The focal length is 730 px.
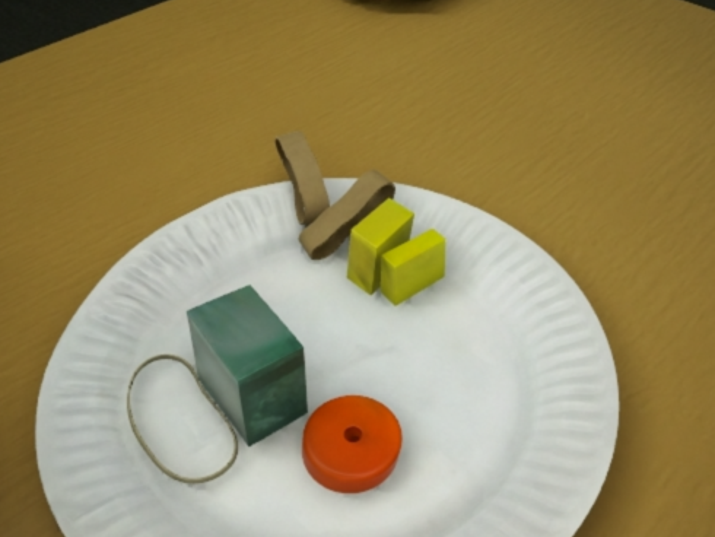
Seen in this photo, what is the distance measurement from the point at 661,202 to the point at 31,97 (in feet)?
1.257

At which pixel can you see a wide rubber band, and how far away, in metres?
[361, 199], 0.344 metres

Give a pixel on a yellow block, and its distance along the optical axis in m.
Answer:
(391, 232), 0.315 m

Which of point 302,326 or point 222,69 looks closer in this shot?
point 302,326

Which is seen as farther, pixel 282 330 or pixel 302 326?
pixel 302 326

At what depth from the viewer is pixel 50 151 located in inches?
16.72

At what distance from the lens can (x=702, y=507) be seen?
26.0 centimetres

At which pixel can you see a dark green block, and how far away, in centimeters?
(229, 336), 26.4 centimeters

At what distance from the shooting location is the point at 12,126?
0.443 metres

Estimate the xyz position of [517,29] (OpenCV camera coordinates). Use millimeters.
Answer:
(116, -172, 524)

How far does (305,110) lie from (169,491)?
260 millimetres

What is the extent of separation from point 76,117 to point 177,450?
0.255 m

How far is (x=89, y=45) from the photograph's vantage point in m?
0.513

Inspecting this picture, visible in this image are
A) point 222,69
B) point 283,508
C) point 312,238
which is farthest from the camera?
point 222,69

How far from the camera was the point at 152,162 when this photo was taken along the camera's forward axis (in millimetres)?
415

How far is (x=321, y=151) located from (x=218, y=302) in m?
0.168

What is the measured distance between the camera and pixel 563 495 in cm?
24.4

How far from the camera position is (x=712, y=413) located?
0.946 feet

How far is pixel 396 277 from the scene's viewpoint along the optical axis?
0.314m

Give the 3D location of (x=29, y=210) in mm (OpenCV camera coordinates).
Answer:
(-171, -30, 387)
